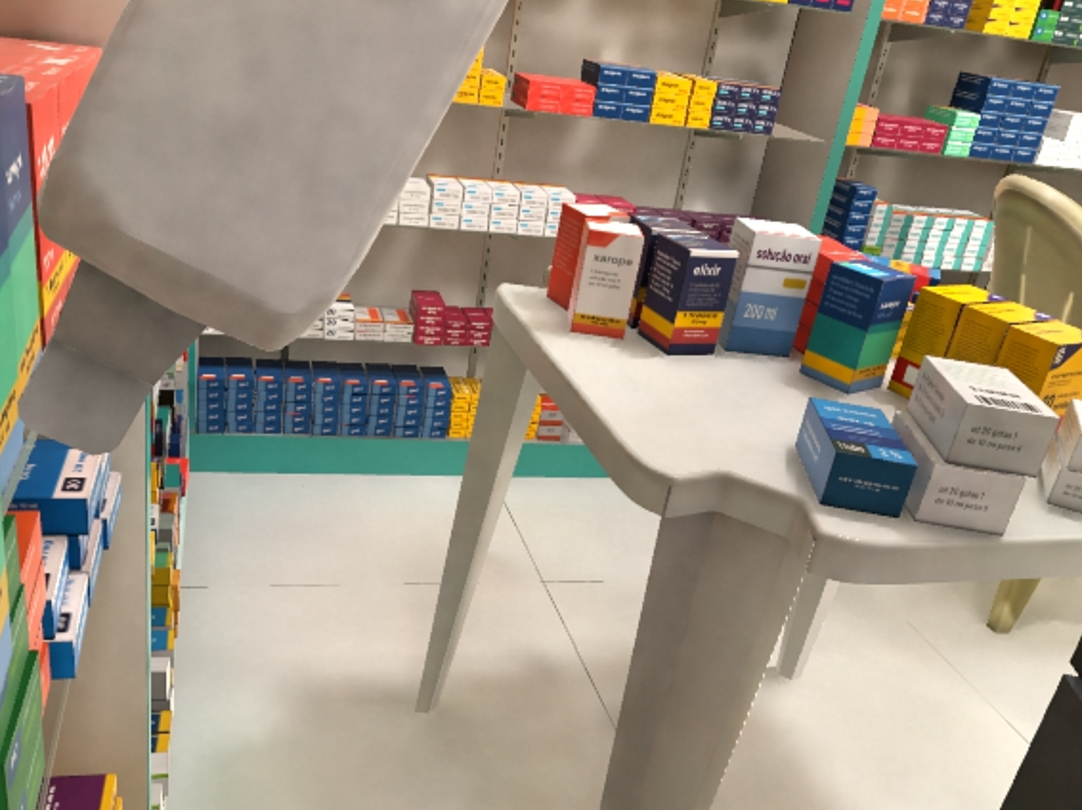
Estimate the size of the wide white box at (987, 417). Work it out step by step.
Real span ≈ 12.6 cm
Edges: (908, 403), (1055, 429)
Apparent span = sqrt((1055 - 908)^2 + (429 - 403)^2) = 149 px
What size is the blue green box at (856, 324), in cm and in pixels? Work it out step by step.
Real span ≈ 13.7 cm
Edges: (835, 389), (876, 264)
Apparent span = sqrt((876 - 835)^2 + (389 - 264)^2) = 132 px
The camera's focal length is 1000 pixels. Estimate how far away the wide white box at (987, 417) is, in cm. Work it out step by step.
Depth = focal length * real span / apparent span = 1000 * 12.6 / 149 = 84.6 cm
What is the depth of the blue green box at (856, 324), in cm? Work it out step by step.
Depth = focal length * real span / apparent span = 1000 * 13.7 / 132 = 103.8 cm
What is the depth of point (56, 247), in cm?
45.3
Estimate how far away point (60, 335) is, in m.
0.163
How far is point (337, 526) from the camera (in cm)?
210.6
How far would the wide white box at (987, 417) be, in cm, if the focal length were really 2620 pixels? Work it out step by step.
Depth = focal length * real span / apparent span = 2620 * 12.6 / 149 = 221.6 cm
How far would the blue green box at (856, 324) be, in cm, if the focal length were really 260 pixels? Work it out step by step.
Depth = focal length * real span / apparent span = 260 * 13.7 / 132 = 27.0 cm
